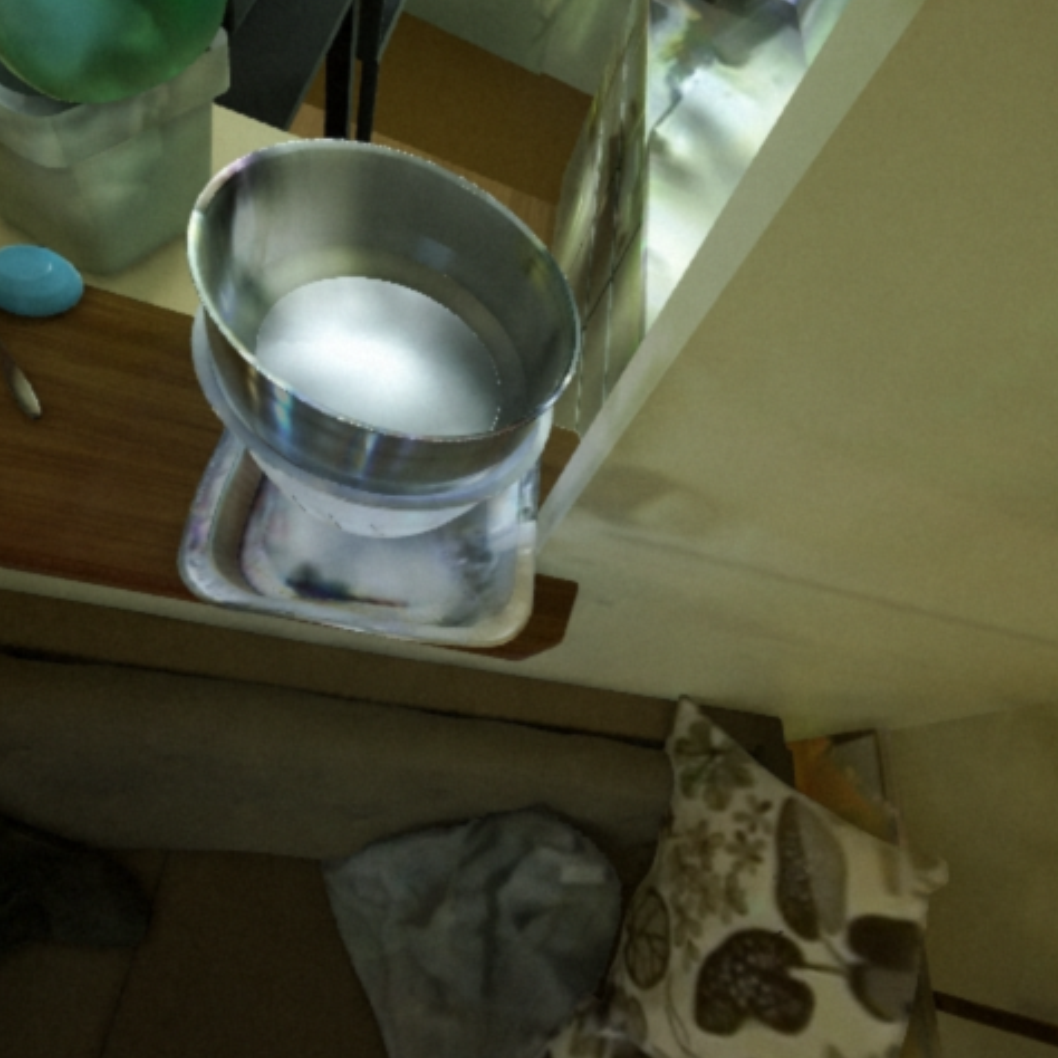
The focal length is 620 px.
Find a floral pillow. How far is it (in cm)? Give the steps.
Pixel: (697, 983)
Endpoints: (647, 874), (923, 941)
Span in pixels = sqrt((923 - 647)^2 + (941 - 874)^2) = 284 px
Physical span: about 36.5 cm
Distance from the camera = focal length * physical span / span in pixels = 620 * 36.5 / 284 = 79.7 cm
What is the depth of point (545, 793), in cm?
88.2
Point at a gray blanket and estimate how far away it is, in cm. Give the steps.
Pixel: (483, 936)
Endpoints: (357, 975), (622, 911)
Span in pixels = sqrt((622 - 357)^2 + (975 - 911)^2) = 273 px
Physical span: about 40.3 cm
Distance from the camera = focal length * physical span / span in pixels = 620 * 40.3 / 273 = 91.5 cm
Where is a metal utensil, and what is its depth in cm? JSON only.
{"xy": [23, 393], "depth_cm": 49.2}
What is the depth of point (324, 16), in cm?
124.3
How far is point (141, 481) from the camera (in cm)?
50.1
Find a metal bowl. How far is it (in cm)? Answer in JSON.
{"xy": [340, 266], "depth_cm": 49.0}
